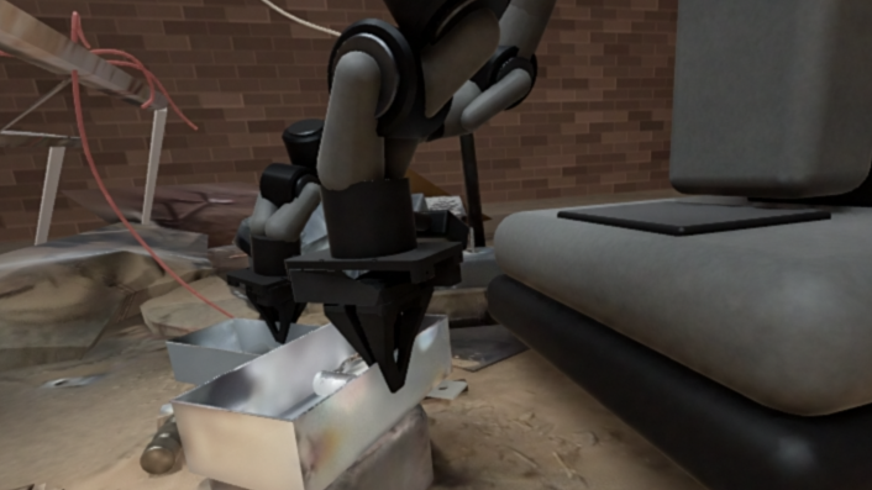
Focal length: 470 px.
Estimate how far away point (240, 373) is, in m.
0.334
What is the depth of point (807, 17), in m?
0.361
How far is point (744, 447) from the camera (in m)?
0.260
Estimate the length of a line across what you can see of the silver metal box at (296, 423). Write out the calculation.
True size ≈ 20.2 cm
Opposite edges: (192, 473), (450, 350)
Apparent size = √((450 − 192)² + (473 − 350)²) = 286 px
